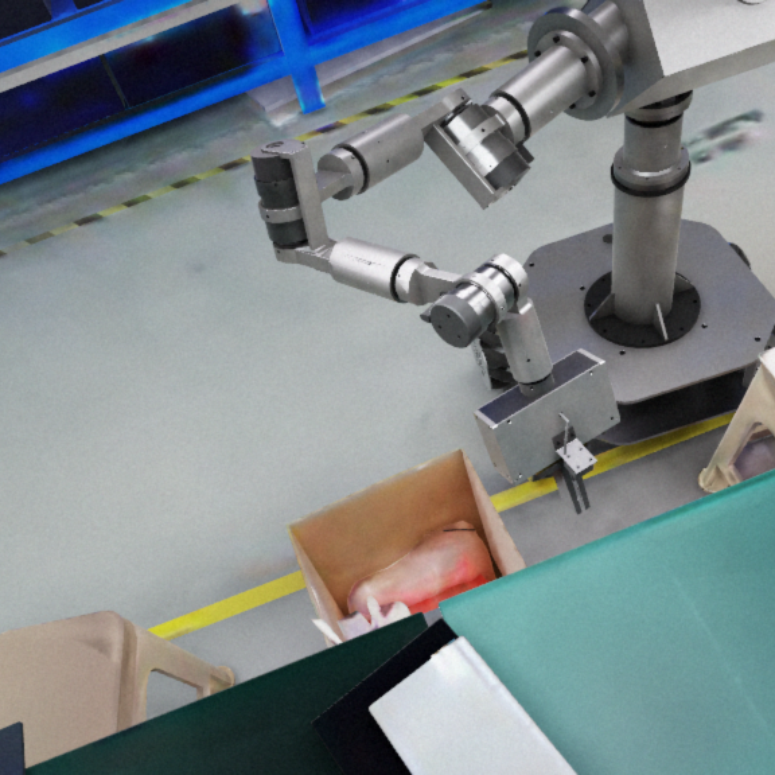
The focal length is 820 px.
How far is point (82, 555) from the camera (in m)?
2.18
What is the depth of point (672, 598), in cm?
101.3
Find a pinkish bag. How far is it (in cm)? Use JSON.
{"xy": [446, 550], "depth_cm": 168.5}
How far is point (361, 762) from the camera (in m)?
0.94
